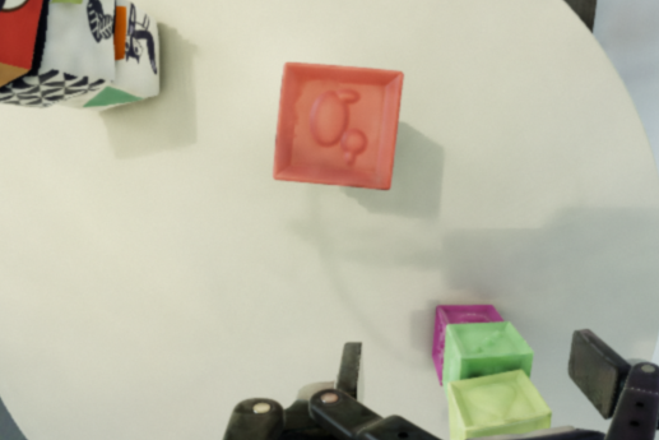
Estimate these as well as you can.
- what's the forward distance to the green cube at (477,353) from the fingertips along the gripper's axis
- 9.4 cm
- Tell me the sideways offset of the green cube at (477,353) relative to the end effector.
- 3.0 cm right
- hmm, the red cube at (321,132)... left of my hand or right?
- left
